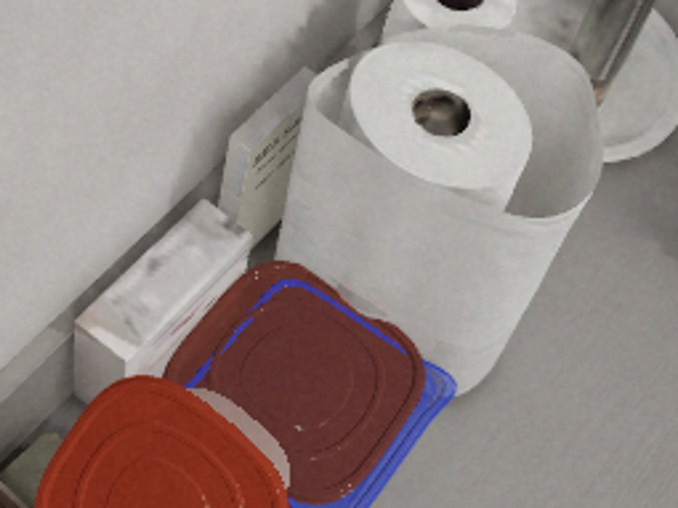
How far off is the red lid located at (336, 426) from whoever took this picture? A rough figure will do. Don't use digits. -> One hundred eleven centimetres.
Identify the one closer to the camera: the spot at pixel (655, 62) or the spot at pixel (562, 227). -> The spot at pixel (562, 227).
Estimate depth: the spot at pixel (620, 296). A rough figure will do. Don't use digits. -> One hundred thirty-one centimetres.
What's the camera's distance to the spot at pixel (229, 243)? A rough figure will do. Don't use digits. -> One hundred thirteen centimetres.
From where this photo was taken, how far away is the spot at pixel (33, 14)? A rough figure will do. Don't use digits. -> Seventy-nine centimetres.
